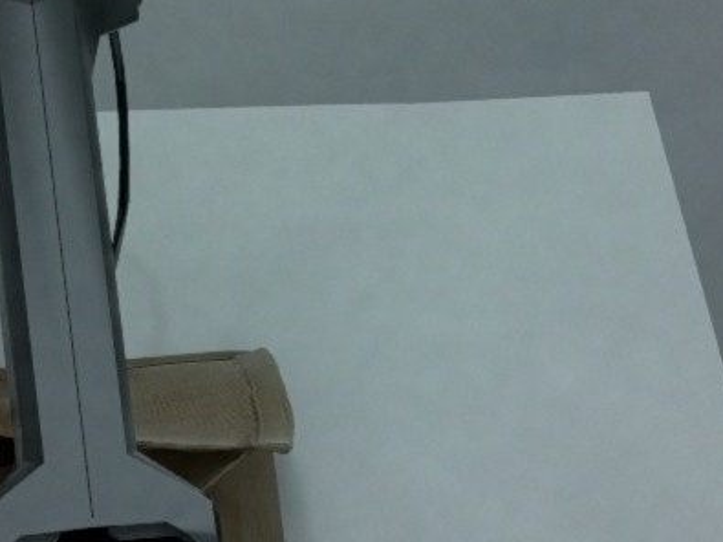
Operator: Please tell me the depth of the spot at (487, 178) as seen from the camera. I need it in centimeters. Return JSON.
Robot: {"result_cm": 309}
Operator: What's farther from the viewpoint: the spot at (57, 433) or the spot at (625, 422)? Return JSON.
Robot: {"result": "spot at (625, 422)"}
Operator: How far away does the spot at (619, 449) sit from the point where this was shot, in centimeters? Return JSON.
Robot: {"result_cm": 290}
